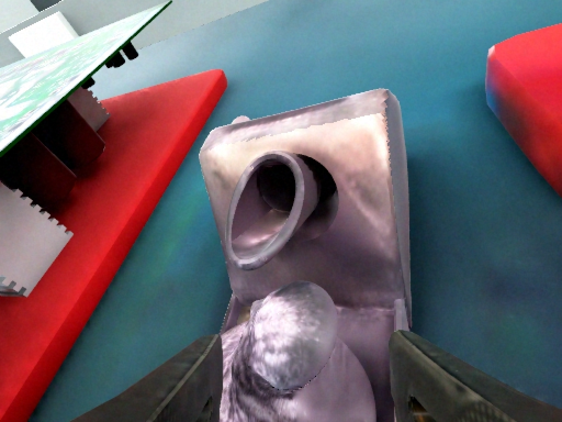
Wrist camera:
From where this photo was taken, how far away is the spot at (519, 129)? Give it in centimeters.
I'd estimate 14.6 centimetres.
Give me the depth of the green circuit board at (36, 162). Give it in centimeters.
Maybe 20.6 centimetres.
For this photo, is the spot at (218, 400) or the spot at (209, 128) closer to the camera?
It's the spot at (218, 400).
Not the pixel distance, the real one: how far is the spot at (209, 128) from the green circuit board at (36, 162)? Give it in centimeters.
Straight line: 12.7 centimetres.
